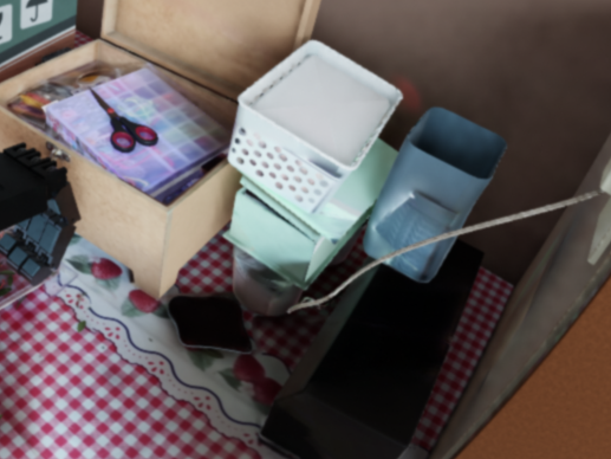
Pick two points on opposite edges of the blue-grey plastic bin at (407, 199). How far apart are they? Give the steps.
Real span ≈ 9.8 cm
Edge pixels: (389, 173), (470, 212)
Apparent span = √((470 − 389)² + (212 − 173)²) = 90 px
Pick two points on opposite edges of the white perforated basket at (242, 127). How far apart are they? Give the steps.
Real span ≈ 14.3 cm
Edge pixels: (250, 86), (363, 158)
Apparent span = √((363 − 250)² + (158 − 86)²) = 134 px
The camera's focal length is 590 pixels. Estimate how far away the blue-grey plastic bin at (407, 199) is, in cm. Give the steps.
Distance from the camera = focal length × real span ÷ apparent span = 590 × 9.8 ÷ 90 = 64.2 cm
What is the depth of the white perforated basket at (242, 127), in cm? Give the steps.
Distance from the camera = focal length × real span ÷ apparent span = 590 × 14.3 ÷ 134 = 63.0 cm
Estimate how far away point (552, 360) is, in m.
0.419
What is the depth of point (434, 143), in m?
0.729
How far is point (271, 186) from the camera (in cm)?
65.1
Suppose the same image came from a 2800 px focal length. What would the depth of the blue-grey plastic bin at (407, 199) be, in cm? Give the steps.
Distance from the camera = focal length × real span ÷ apparent span = 2800 × 9.8 ÷ 90 = 304.9 cm
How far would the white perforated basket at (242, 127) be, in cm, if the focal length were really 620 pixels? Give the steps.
Distance from the camera = focal length × real span ÷ apparent span = 620 × 14.3 ÷ 134 = 66.2 cm
